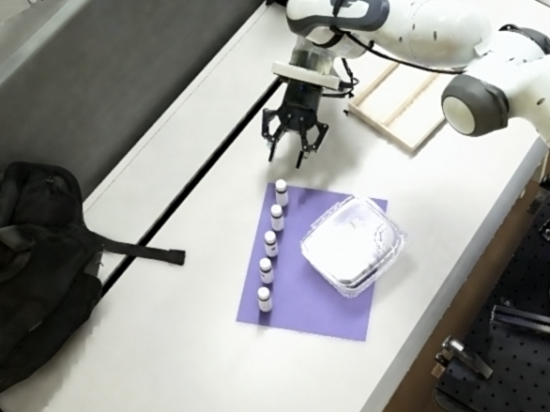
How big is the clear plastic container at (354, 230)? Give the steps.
Real span ≈ 18.6 cm
Edge pixels: (322, 274), (385, 212)
Span in pixels = √((385 − 322)² + (274 − 212)²) = 88 px
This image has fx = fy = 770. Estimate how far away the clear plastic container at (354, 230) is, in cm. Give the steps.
Distance = focal length × real span / span in pixels = 770 × 18.6 / 88 = 162.8 cm
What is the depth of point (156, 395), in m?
1.48
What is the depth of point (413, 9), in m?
1.28
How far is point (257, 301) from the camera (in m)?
1.55
